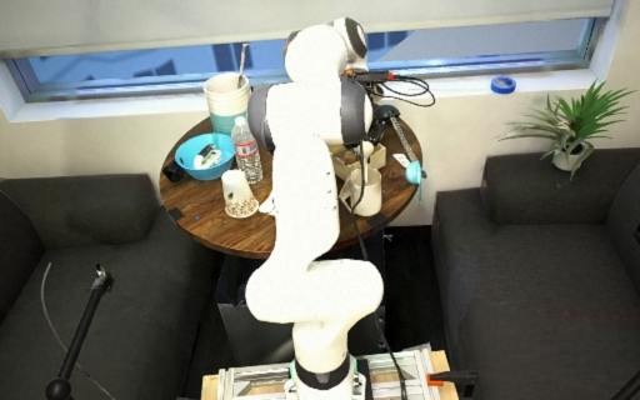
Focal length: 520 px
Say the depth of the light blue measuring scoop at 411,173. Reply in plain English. Relative to the camera, the light blue measuring scoop at 411,173 sits at a depth of 137 cm.
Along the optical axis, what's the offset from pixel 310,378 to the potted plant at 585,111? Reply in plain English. The front-to-back separation from pixel 310,378 back to the potted plant at 585,111 is 92 cm.
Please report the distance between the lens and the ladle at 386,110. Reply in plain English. The range from the camera to the ladle at 386,110 is 157 cm.
